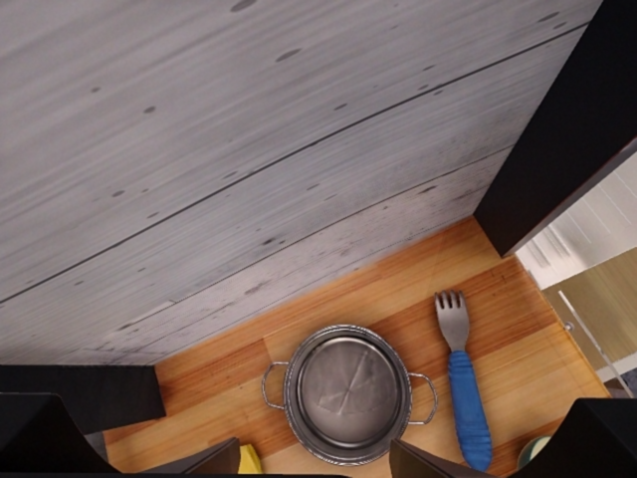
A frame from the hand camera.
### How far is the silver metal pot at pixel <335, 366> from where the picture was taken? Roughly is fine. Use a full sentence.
Seen from the camera, the silver metal pot at pixel <335, 366> lies at a depth of 13 inches.

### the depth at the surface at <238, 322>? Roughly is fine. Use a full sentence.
The photo places the surface at <238, 322> at a depth of 13 inches.

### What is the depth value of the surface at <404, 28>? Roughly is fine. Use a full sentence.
From the lens, the surface at <404, 28> is about 5 inches away.

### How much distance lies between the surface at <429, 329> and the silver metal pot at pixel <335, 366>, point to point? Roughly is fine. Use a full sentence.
In the real scene, the surface at <429, 329> and the silver metal pot at pixel <335, 366> are separated by 3 inches, point to point.

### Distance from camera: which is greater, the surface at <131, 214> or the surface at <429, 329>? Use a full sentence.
Seen from the camera, of the surface at <131, 214> and the surface at <429, 329> the further one is the surface at <429, 329>.

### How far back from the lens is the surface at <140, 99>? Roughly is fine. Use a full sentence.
The camera is separated from the surface at <140, 99> by 4 inches.

